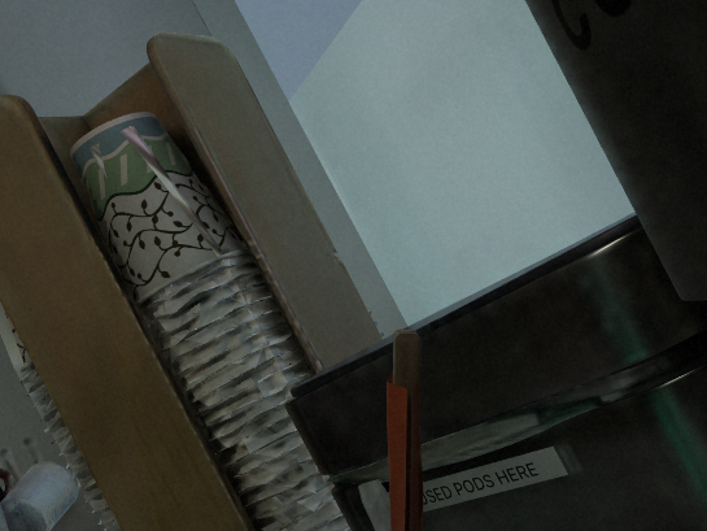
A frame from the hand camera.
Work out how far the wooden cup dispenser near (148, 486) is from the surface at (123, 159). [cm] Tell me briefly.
It comes to 20.7cm.
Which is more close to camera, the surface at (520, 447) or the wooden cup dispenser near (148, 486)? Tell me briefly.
It's the surface at (520, 447).
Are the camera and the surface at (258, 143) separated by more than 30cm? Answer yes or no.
Yes.
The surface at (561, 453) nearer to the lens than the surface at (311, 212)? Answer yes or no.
Yes.
